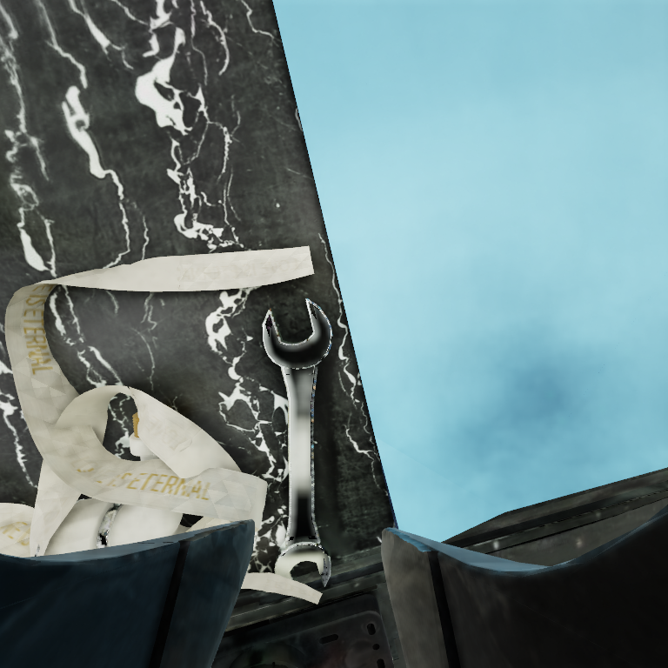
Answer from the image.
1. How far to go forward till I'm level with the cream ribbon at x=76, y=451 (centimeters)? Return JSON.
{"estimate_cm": 4.7}
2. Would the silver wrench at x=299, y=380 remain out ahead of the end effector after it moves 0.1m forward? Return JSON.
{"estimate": false}
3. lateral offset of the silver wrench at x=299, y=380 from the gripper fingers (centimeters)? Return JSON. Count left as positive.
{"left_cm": 1.7}
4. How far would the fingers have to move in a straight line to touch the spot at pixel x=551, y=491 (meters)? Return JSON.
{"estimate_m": 0.211}
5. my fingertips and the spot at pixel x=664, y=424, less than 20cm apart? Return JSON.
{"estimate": false}
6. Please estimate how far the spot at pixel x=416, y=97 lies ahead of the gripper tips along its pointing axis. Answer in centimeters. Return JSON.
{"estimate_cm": 7.5}
